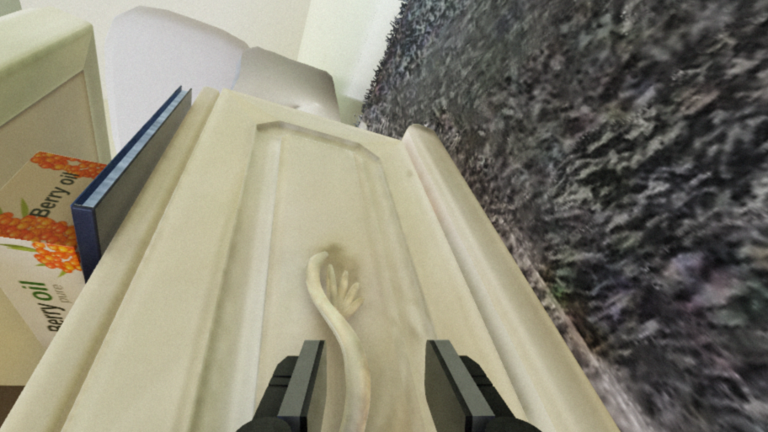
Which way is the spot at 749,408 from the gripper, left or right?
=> right
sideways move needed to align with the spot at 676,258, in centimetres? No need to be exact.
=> right: 17 centimetres
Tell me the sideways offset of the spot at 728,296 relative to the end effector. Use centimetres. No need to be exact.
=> right: 18 centimetres
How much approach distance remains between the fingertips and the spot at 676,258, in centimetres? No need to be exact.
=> 8 centimetres
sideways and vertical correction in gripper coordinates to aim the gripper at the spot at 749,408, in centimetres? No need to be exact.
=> right: 17 centimetres and down: 4 centimetres
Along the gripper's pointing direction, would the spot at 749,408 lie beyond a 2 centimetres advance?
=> yes
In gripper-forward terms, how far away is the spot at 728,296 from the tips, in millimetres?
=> 57 millimetres
